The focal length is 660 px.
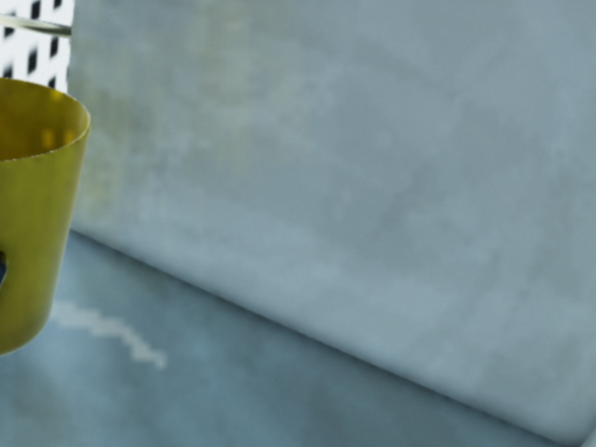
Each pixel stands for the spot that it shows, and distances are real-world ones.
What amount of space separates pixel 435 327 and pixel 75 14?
20.0cm

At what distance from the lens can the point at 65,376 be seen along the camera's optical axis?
9.26 inches

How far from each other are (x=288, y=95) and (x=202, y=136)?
4.3 centimetres

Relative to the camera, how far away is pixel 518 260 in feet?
0.799

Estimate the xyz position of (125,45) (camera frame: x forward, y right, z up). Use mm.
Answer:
(257, -70, 74)

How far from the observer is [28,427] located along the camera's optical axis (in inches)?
8.28

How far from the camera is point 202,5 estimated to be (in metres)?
0.239

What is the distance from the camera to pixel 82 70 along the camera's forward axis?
10.62 inches

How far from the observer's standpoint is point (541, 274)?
0.796 feet

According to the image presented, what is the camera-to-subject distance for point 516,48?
210 mm

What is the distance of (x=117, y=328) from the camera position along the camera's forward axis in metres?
0.265

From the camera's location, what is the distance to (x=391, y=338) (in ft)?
0.913

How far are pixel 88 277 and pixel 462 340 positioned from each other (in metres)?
0.167

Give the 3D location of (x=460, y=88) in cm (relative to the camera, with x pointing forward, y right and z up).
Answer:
(22.3, 5.8, 4.6)

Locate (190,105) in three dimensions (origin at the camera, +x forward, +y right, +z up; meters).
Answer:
(0.261, -0.043, 0.048)

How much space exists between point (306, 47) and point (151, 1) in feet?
0.215
